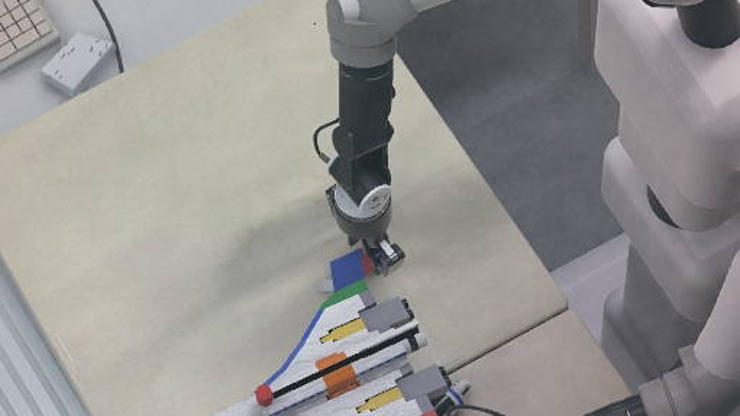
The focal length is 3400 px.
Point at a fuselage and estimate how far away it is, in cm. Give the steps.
Position in the image: (304, 394)
Endpoints: (313, 365), (329, 399)
Apparent span = sqrt((329 - 313)^2 + (399 - 365)^2) = 38 px
Physical span: about 5.0 cm
Distance from the camera = focal length * physical span / apparent span = 3400 * 5.0 / 38 = 447.4 cm
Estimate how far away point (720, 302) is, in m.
4.038
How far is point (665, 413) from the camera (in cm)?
407.7
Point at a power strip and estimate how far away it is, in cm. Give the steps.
Position in the image: (80, 51)
Endpoints: (55, 85), (96, 37)
Apparent span = sqrt((96 - 55)^2 + (85 - 37)^2) = 63 px
Physical span: about 9.0 cm
Distance from the camera = focal length * physical span / apparent span = 3400 * 9.0 / 63 = 485.7 cm
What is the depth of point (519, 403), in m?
4.398
